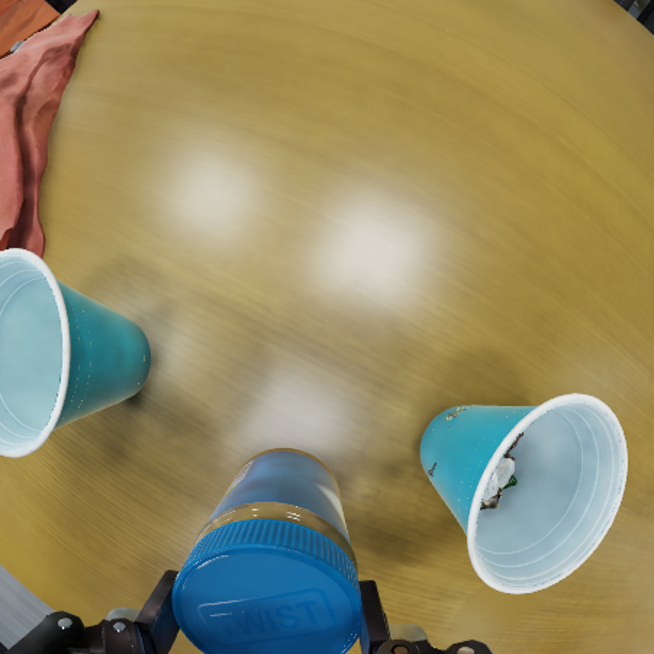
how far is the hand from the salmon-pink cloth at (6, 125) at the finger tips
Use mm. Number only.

409

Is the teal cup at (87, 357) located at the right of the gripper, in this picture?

no

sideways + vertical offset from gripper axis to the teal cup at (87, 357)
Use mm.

86 to the left / 97 up

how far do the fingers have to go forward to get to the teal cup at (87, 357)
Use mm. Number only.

11

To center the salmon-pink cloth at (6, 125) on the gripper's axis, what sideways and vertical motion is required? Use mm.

264 to the left / 308 up

